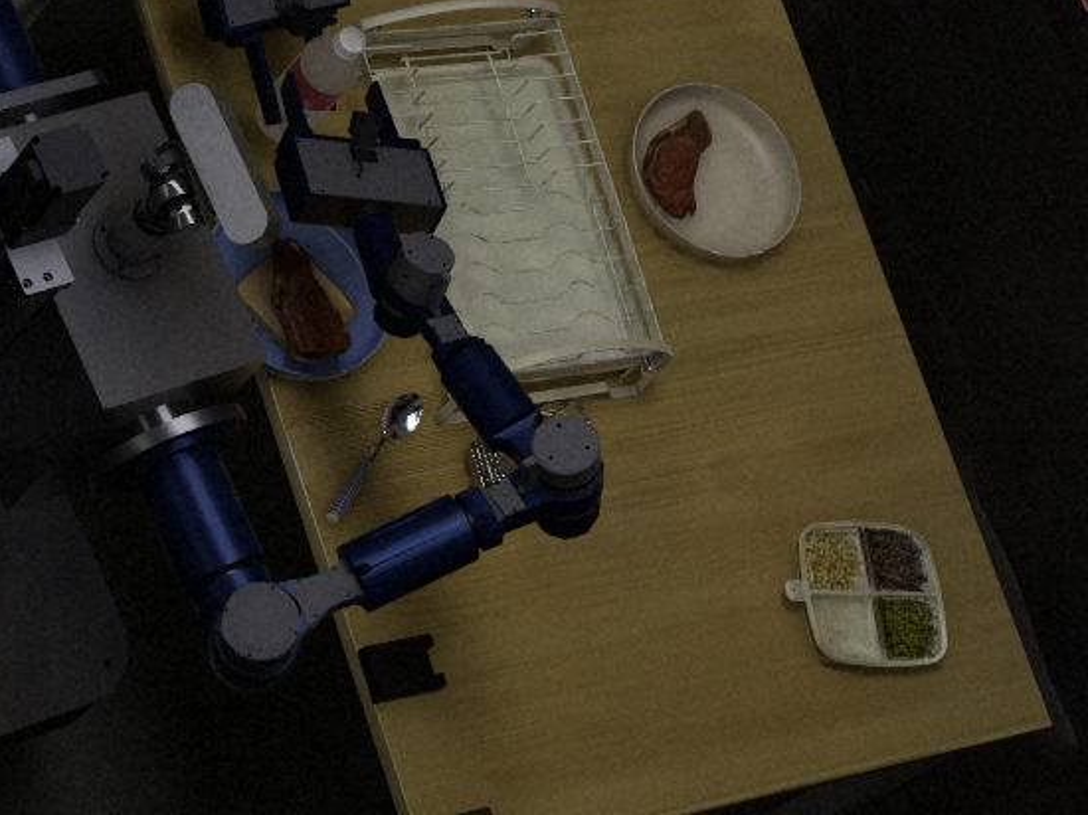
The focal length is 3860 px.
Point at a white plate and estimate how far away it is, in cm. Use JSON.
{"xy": [750, 220], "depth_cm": 431.4}
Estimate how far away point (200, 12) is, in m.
3.971
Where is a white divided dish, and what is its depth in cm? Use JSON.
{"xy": [936, 592], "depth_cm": 419.9}
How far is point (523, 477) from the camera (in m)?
3.486
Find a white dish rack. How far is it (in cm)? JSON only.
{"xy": [647, 372], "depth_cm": 408.0}
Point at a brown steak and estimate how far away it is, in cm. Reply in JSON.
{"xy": [289, 291], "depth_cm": 396.7}
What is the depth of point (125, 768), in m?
4.553
